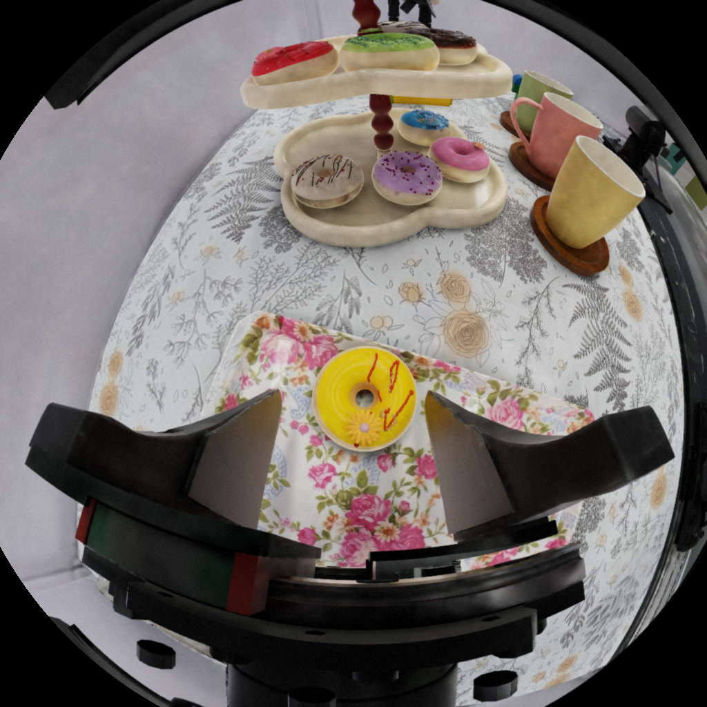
Is the gripper more to the left than the yellow donut at <382, 381> is? True or false?
True.
tcp to the pink cup at <553, 117> along the approach axis, how far
232mm or so.
Is the brown saucer at <585, 261> at a distance of less than 360mm from the tips of the gripper fingers? True or false?
True.
how far in front of the tool tip is the yellow donut at <382, 381>, along the approach
19mm along the approach axis.
